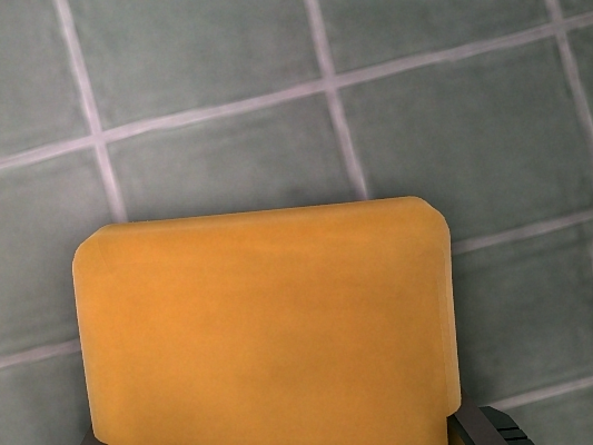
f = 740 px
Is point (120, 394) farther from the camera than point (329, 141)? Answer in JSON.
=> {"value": false}
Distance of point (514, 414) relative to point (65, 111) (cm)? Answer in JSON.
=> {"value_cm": 11.4}
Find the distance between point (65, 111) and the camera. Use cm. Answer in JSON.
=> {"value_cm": 14.6}
